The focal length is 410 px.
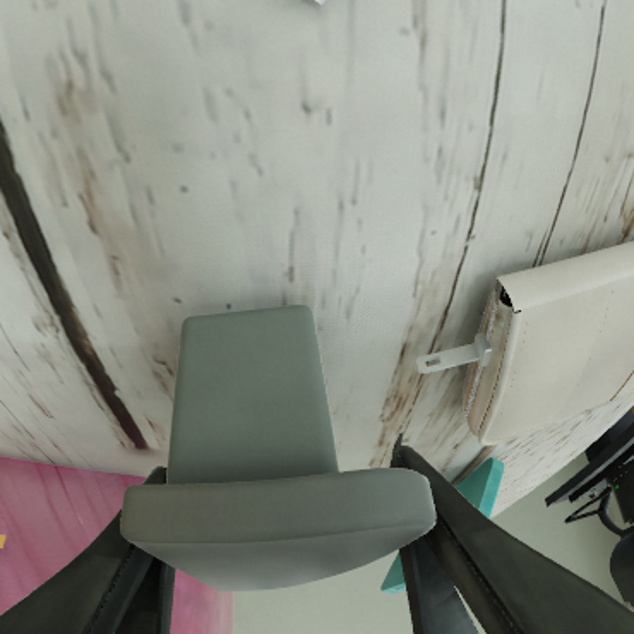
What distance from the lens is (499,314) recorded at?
0.375ft

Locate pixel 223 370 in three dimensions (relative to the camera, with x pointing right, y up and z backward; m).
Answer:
(-0.021, -0.012, -0.091)

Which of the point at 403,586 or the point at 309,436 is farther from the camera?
the point at 403,586

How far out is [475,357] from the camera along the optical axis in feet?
0.42

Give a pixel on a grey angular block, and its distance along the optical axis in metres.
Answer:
(263, 418), 0.083 metres

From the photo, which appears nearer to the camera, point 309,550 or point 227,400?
point 309,550

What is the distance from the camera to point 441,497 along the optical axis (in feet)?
0.24

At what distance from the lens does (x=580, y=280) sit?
0.354 ft

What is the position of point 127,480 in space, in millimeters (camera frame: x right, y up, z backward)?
(-105, -97, -206)

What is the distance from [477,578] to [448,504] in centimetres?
1.9

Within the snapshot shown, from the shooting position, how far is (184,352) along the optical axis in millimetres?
95

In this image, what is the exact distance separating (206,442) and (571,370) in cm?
12.7

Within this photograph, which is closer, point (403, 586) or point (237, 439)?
point (237, 439)

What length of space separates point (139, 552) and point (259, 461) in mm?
30

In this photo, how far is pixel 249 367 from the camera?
9.2 cm

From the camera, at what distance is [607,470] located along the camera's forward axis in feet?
1.16

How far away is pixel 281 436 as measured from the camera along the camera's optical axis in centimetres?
8.1

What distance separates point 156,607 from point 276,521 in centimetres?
4.9
